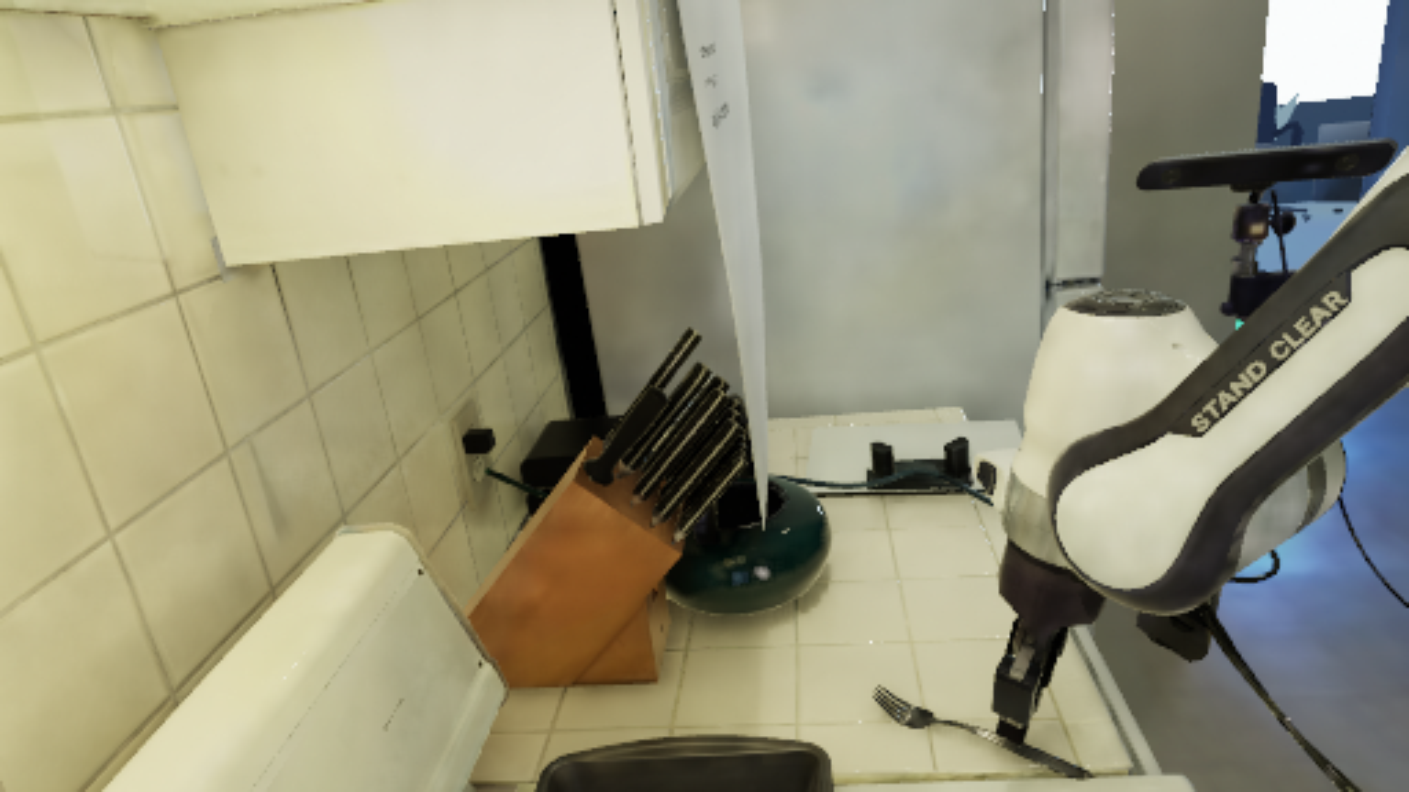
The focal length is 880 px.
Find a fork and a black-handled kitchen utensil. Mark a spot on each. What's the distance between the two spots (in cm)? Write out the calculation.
Fork: pixel (1030, 752), depth: about 70.5 cm
Black-handled kitchen utensil: pixel (626, 438), depth: about 77.2 cm
Gap across the image: about 41.3 cm
Depth gap = 77.2 - 70.5 = 6.7 cm
Total distance = sqrt(gap across the image^2 + depth gap^2) = sqrt(41.3^2 + 6.7^2) = 41.8 cm
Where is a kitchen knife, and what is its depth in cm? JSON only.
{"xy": [661, 468], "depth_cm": 78.6}
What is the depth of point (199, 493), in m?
0.568
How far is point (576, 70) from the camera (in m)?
0.536
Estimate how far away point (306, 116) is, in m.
0.561
